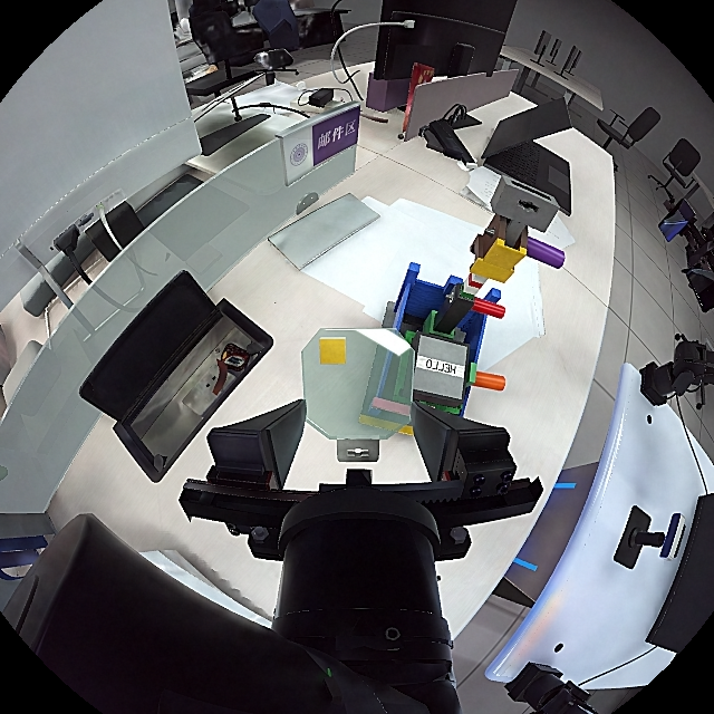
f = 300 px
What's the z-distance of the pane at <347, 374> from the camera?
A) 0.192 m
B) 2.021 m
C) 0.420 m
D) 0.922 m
A
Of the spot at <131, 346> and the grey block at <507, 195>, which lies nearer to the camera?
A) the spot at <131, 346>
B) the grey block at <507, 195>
B
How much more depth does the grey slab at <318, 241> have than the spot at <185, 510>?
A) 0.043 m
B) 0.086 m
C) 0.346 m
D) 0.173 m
C
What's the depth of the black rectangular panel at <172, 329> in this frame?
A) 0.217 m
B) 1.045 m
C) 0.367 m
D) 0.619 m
C
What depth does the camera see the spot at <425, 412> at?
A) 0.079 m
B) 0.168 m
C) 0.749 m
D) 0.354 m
B
